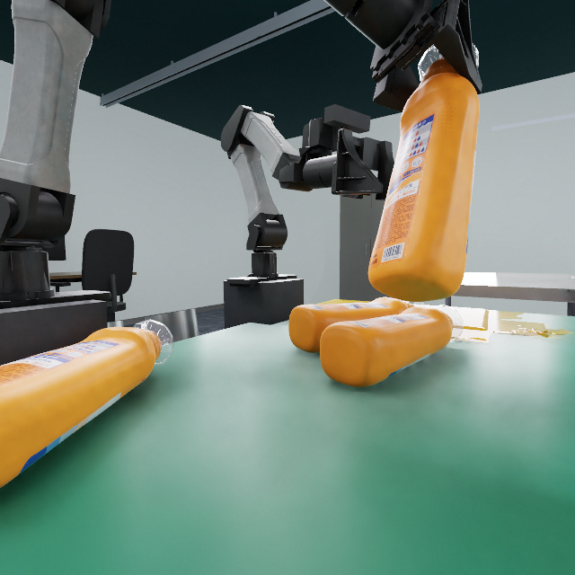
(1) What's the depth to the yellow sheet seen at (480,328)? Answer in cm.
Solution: 70.2 centimetres.
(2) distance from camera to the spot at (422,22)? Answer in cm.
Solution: 34.1 centimetres.
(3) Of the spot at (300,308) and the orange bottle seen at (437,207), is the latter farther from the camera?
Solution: No.
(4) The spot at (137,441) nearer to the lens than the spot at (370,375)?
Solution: Yes.
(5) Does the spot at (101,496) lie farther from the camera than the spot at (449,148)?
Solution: No.
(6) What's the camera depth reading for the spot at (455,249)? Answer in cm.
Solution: 30.5 centimetres.
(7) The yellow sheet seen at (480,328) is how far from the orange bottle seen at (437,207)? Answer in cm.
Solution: 49.3 centimetres.
